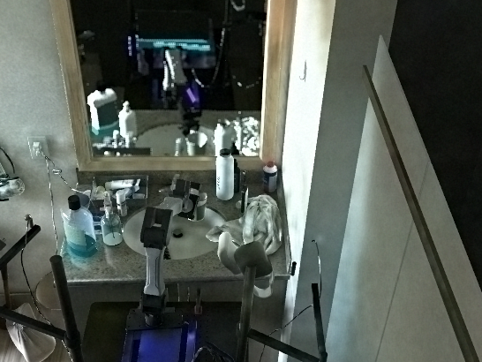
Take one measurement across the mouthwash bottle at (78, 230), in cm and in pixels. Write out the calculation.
True size: about 11.2 cm
Edge pixels: (65, 233), (94, 227)
Apparent size = sqrt((94 - 65)^2 + (233 - 227)^2) = 30 px
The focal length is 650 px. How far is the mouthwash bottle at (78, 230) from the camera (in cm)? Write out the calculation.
Depth = focal length * true size / apparent size = 650 * 11.2 / 30 = 242.7 cm
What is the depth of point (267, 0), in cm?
243.0
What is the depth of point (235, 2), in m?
2.416
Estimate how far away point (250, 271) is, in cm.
181.7
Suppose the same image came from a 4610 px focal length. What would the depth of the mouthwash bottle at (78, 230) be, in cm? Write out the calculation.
Depth = focal length * true size / apparent size = 4610 * 11.2 / 30 = 1721.1 cm
